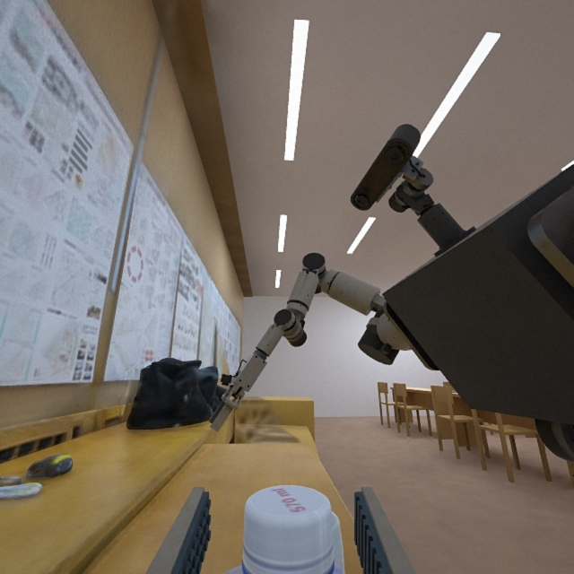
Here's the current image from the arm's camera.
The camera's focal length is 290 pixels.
How far am I from pixel 542,235, measured at the fingertips? Reply in plain English.
=> The gap from the gripper tips to pixel 542,235 is around 326 millimetres.
Pixel 569,229 — left of the gripper or not?
=> no
What's the depth to pixel 543,243? Reply in plain English.
=> Measured from the camera, pixel 543,243 is 279 millimetres away.
